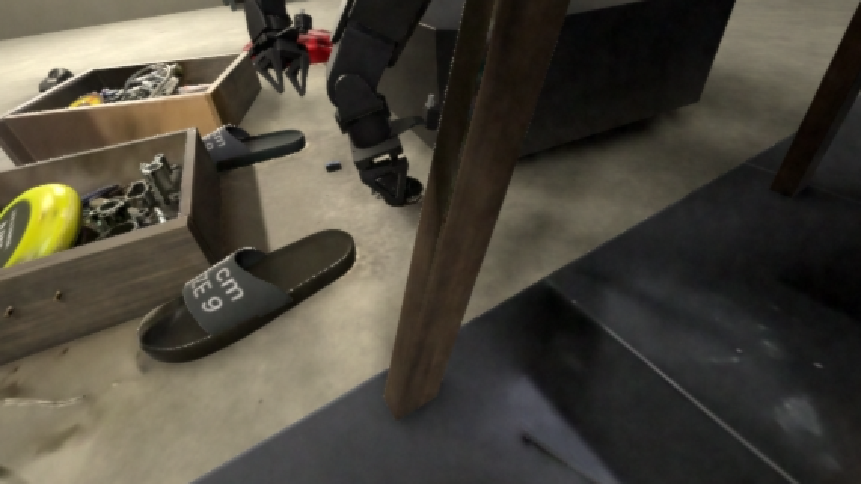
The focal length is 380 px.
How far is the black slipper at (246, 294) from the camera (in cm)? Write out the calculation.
Physical size ≈ 9.0 cm
Edges: (224, 259), (265, 324)
Apparent size = √((265 − 224)² + (324 − 259)²) = 77 px
Depth = focal length × physical size ÷ apparent size = 380 × 9.0 ÷ 77 = 44.4 cm
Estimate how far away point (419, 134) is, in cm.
72.4
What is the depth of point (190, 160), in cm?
58.1
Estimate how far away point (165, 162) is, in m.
0.642
